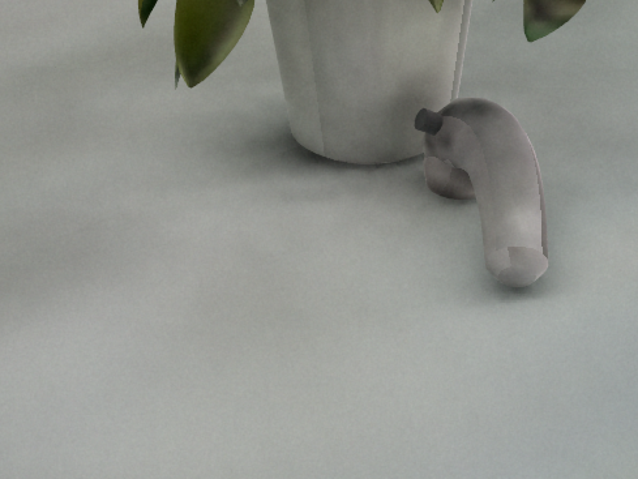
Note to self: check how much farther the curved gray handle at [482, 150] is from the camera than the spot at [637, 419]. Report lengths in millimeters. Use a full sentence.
The curved gray handle at [482, 150] sits deeper in the scene than the spot at [637, 419], by 75 millimeters.
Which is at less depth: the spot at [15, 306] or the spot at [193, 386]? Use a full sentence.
In the depth comparison of the spot at [15, 306] and the spot at [193, 386], the closer one is the spot at [193, 386].
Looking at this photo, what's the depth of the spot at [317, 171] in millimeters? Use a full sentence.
The estimated depth of the spot at [317, 171] from the camera is 414 millimeters.
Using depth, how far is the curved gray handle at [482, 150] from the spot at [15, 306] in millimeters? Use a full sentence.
As the crow flies, the curved gray handle at [482, 150] to the spot at [15, 306] is 248 millimeters.
